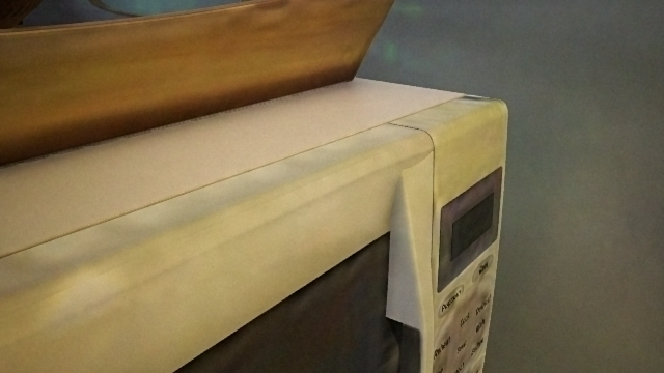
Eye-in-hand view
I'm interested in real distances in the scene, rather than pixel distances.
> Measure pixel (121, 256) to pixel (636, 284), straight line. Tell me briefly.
Just about 15.5 inches.
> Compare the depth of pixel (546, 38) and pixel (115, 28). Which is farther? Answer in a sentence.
My answer is pixel (546, 38).
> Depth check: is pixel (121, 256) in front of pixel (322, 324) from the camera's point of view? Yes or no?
Yes.
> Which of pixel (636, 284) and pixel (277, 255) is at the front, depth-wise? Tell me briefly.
Closer: pixel (277, 255)
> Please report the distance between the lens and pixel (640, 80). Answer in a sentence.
That's 15.2 inches.
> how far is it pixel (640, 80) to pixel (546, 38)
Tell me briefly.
Somewhere around 2.6 inches.
